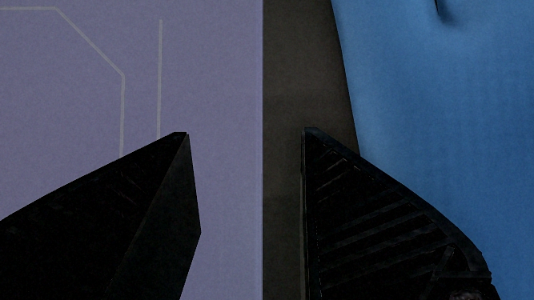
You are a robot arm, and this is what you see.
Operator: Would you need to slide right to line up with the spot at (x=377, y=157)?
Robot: Yes
